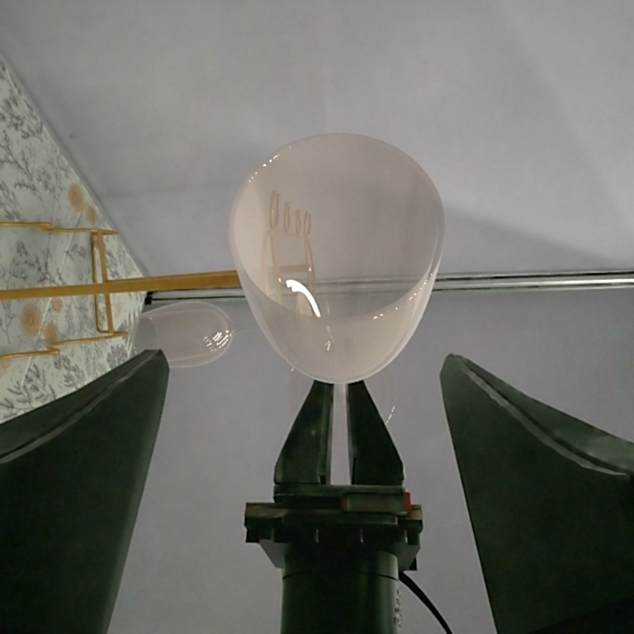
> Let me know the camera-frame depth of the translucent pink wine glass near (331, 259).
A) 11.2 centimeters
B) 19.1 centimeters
B
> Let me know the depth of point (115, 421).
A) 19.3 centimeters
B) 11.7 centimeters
B
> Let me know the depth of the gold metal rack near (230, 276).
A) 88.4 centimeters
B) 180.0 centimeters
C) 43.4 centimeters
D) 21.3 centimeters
C
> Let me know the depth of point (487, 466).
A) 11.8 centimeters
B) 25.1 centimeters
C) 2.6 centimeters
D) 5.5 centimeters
A
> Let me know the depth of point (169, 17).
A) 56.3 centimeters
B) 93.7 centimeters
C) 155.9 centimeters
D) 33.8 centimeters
A
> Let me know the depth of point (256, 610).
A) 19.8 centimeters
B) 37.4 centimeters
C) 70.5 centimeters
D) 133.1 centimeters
C
